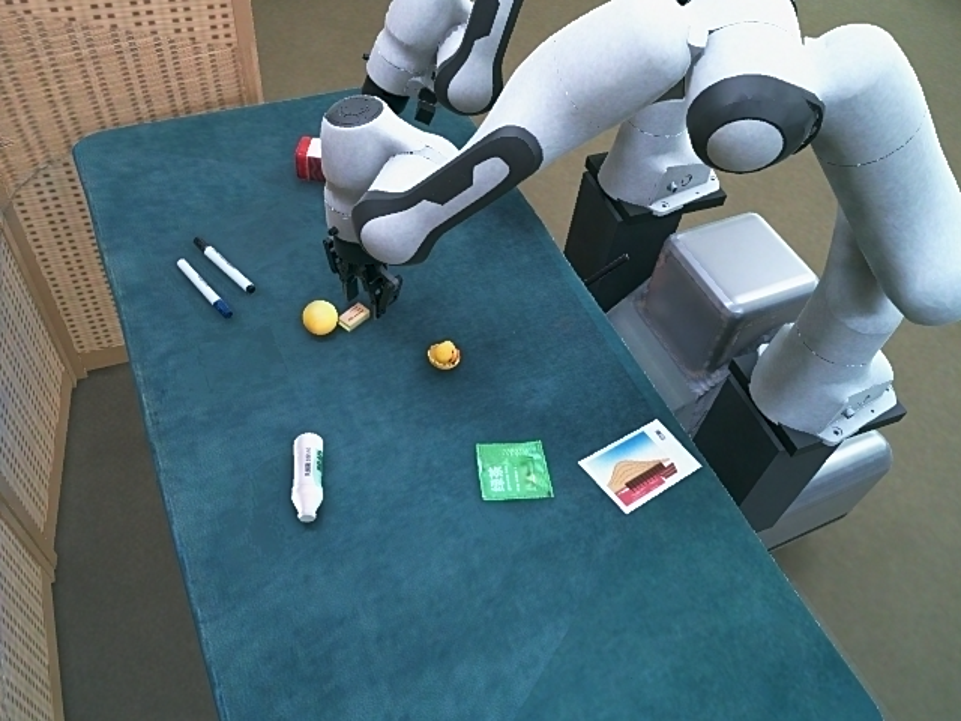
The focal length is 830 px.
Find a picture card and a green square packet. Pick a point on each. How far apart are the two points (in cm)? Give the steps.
Picture card: at (632, 475), depth ≈ 113.3 cm
Green square packet: at (499, 461), depth ≈ 112.0 cm
Gap across the image ≈ 18.5 cm
Depth gap = 113.3 − 112.0 = 1.3 cm
Straight-line distance = √(gap across the image² + depth gap²) = √(18.5² + 1.3²) = 18.5 cm
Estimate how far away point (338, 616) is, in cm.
97.5
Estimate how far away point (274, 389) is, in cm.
116.4
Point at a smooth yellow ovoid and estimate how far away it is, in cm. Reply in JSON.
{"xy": [316, 314], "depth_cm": 120.0}
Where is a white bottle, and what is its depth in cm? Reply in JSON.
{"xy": [310, 478], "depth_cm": 104.3}
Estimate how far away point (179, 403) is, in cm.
113.5
